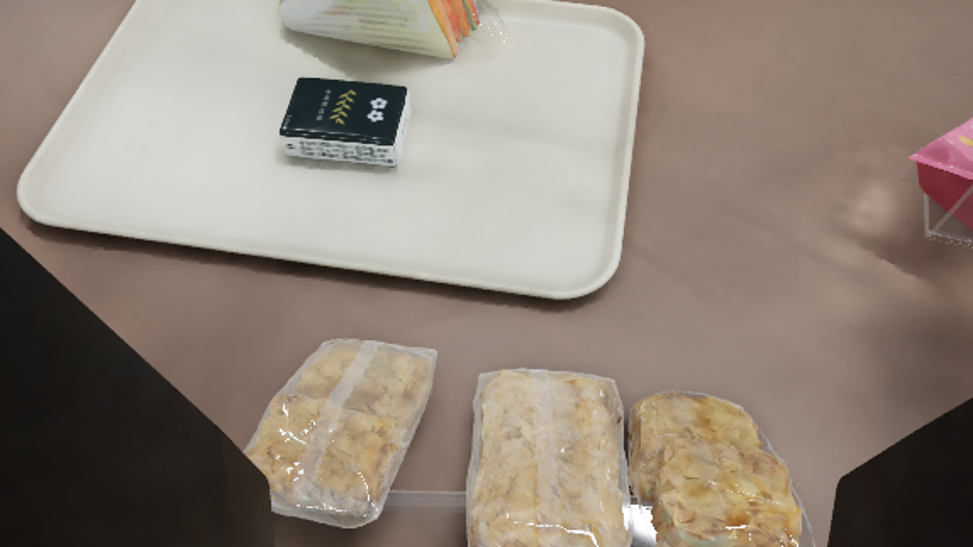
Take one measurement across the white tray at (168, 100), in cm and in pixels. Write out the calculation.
Physical size ≈ 38.4 cm
Edges: (76, 90), (632, 159)
Size in the image = √((632 - 76)² + (159 - 90)²) = 560 px
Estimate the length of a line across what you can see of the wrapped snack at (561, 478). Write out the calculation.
Physical size ≈ 7.3 cm
Edges: (468, 478), (627, 478)
Size in the image = 627 - 468 = 159 px
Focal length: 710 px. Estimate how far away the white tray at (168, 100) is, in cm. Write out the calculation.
Depth = focal length · physical size / size in the image = 710 · 38.4 / 560 = 48.7 cm
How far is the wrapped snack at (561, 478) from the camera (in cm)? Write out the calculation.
Depth = focal length · physical size / size in the image = 710 · 7.3 / 159 = 32.6 cm
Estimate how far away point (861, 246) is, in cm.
43.7
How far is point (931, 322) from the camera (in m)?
0.41
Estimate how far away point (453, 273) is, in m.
0.42
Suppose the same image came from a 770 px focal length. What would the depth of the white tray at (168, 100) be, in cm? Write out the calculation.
Depth = focal length · physical size / size in the image = 770 · 38.4 / 560 = 52.8 cm
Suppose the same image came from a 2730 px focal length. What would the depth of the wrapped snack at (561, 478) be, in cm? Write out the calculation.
Depth = focal length · physical size / size in the image = 2730 · 7.3 / 159 = 125.3 cm
